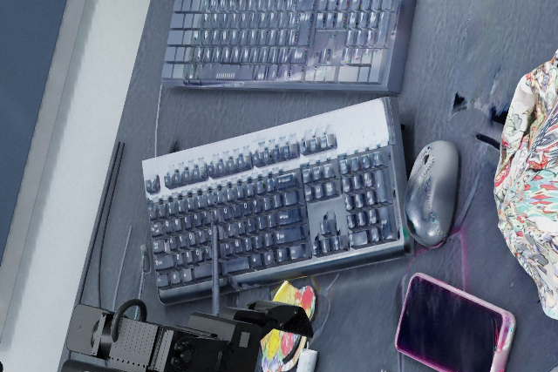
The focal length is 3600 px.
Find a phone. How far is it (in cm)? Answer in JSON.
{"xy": [463, 324], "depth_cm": 352.4}
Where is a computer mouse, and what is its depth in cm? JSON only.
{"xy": [426, 206], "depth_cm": 357.6}
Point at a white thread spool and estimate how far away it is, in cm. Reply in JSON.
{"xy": [303, 371], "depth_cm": 373.1}
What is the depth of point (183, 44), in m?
4.009
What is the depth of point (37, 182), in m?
4.084
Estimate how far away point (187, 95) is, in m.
4.033
